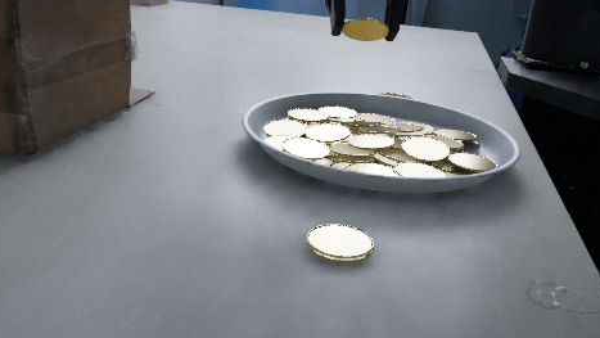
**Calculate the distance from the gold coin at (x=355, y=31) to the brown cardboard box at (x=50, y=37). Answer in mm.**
202mm

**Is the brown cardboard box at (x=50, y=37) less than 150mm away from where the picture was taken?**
no

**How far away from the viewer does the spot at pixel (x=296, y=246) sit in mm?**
283mm

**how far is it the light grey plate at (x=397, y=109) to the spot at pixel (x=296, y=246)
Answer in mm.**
255mm

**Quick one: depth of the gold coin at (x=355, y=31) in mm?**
410mm

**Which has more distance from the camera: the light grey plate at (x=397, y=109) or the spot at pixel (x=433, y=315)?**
the light grey plate at (x=397, y=109)

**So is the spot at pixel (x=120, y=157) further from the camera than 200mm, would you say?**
yes

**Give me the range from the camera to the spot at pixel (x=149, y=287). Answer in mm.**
241mm

